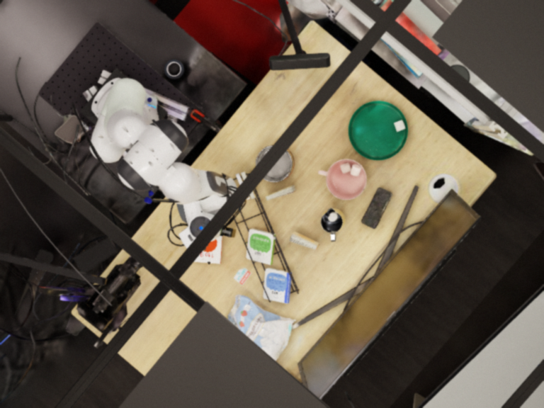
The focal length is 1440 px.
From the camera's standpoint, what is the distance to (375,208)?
4510mm

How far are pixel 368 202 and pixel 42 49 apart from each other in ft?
3.811

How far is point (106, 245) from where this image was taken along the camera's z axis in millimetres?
5373

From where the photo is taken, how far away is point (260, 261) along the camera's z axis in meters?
4.558

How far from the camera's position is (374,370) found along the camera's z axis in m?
5.328

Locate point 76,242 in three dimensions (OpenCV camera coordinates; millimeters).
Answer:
(-734, 145, 5414)

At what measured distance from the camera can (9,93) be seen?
184.09 inches

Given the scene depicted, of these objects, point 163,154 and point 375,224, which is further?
point 375,224

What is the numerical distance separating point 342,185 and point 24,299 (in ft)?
5.007

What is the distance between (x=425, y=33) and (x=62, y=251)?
175.9cm

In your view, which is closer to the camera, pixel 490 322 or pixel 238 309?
pixel 238 309

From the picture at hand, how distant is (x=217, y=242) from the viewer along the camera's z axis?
4.583 metres

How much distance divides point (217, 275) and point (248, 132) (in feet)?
1.537

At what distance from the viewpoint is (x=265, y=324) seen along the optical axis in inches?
177.13

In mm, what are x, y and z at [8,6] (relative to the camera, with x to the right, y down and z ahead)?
(-849, -639, 4662)

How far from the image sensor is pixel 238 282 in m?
4.596

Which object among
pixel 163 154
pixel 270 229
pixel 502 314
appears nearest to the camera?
pixel 163 154
